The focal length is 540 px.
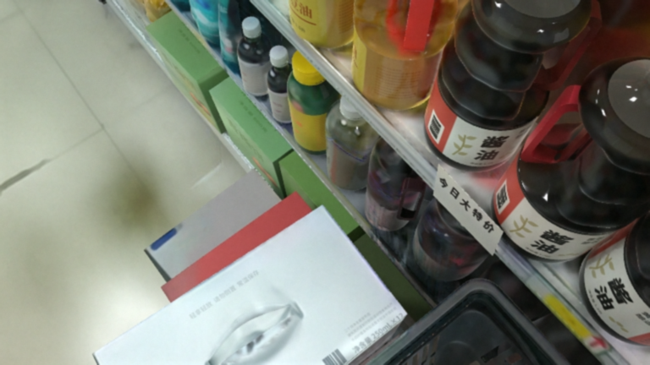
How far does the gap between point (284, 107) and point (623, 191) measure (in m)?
0.639

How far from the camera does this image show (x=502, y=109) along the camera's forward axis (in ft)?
1.424

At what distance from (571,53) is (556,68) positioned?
0.032 m

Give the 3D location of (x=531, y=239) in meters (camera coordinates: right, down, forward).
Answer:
(0.180, 0.050, 0.469)

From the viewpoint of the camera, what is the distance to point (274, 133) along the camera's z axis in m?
1.179

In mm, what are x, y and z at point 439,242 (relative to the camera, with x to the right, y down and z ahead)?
(155, 81, 723)

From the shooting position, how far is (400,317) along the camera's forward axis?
21.19 inches

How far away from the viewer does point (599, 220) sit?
1.296ft

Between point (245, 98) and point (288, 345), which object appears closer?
point (288, 345)

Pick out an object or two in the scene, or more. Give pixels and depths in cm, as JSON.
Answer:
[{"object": "soy sauce bottle", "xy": [486, 81], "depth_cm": 41.5}, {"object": "shopping basket", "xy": [481, 318], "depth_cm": 55.4}]

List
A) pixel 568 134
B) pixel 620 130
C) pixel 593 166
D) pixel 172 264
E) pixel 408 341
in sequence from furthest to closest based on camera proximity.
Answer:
pixel 172 264 > pixel 408 341 > pixel 568 134 > pixel 593 166 > pixel 620 130

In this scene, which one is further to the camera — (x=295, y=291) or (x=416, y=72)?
(x=295, y=291)

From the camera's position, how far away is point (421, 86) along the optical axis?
0.540 meters

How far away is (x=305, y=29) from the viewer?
23.25 inches

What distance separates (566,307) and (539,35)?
0.836 ft

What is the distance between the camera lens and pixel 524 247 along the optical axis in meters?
0.489

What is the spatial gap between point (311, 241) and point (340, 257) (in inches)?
1.40

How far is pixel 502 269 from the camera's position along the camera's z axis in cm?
63.5
